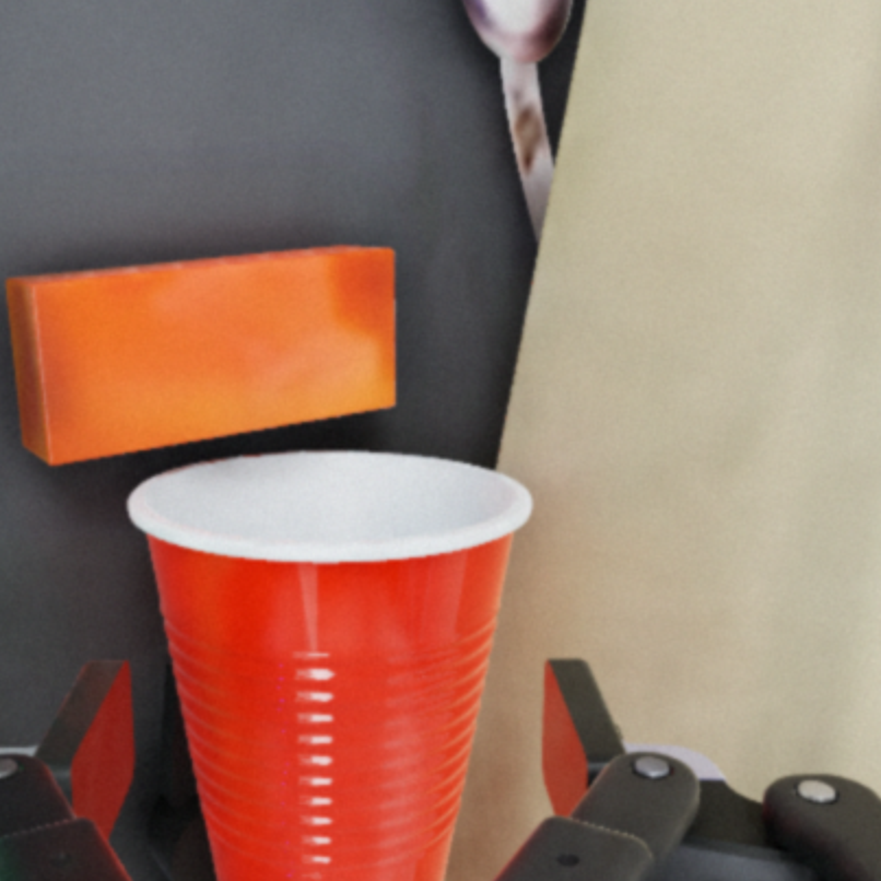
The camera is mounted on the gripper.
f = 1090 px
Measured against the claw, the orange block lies left.
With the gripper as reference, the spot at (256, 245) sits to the left.
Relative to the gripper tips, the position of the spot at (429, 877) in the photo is lower.
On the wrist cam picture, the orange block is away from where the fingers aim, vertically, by 0.054 m up.
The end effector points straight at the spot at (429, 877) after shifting 0.018 m right and 0.044 m down.
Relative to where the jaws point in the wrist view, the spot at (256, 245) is 0.074 m up.
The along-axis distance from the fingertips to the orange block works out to 0.029 m.
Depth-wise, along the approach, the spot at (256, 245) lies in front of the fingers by 0.062 m.
